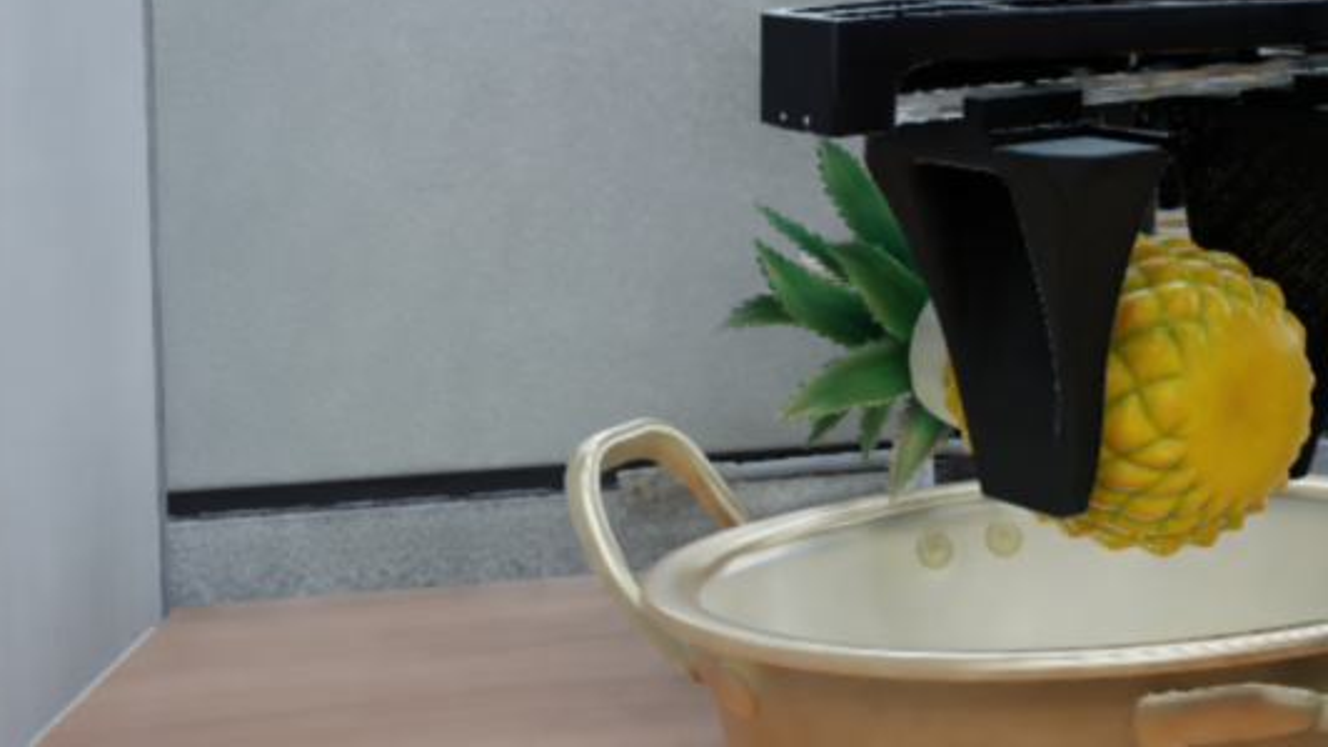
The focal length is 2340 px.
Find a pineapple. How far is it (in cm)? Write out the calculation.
Location: (1236, 366)
Opposite edges: (1138, 546), (1250, 269)
Span in pixels = √((1250 − 1138)² + (546 − 269)²) = 299 px
Physical span ≈ 5.3 cm
Distance = focal length × physical span ÷ span in pixels = 2340 × 5.3 ÷ 299 = 41.5 cm
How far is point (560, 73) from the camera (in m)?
0.80
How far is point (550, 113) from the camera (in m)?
0.80
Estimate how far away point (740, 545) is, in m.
0.50
